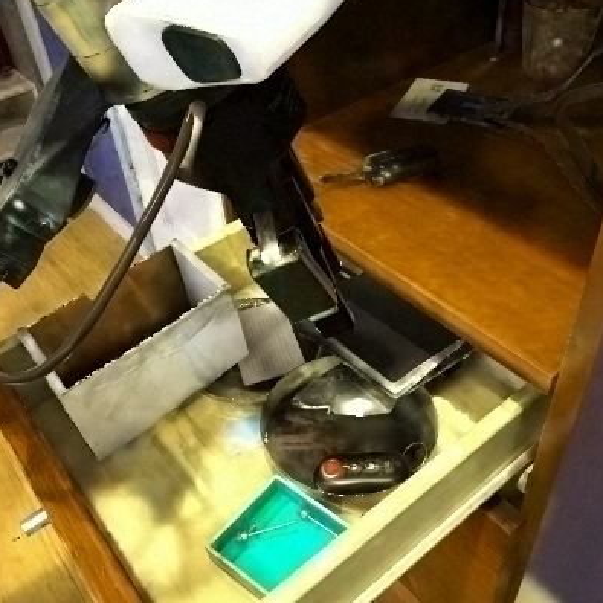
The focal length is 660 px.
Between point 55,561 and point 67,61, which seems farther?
point 55,561

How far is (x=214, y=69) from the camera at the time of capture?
239 mm

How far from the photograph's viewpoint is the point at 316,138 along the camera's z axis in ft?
1.949

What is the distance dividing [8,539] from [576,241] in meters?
1.509

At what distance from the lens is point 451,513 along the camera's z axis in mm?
434

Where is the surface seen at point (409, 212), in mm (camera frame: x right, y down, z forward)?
(81, -67, 499)

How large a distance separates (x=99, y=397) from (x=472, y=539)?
11.50 inches

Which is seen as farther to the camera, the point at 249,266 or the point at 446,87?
the point at 446,87

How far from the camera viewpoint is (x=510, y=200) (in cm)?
50.2

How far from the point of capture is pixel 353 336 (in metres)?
0.506

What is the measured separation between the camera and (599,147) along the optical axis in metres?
0.549

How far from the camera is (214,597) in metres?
0.421

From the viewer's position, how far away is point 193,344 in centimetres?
50.0

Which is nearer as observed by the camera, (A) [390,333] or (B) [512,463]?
(B) [512,463]

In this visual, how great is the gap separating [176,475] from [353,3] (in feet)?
1.384

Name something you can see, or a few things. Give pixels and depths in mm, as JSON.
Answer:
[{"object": "small cup", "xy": [577, 19], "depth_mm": 592}]

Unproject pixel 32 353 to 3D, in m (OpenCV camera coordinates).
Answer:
(-0.191, 0.037, 0.468)

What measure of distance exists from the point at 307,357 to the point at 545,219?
0.715 ft
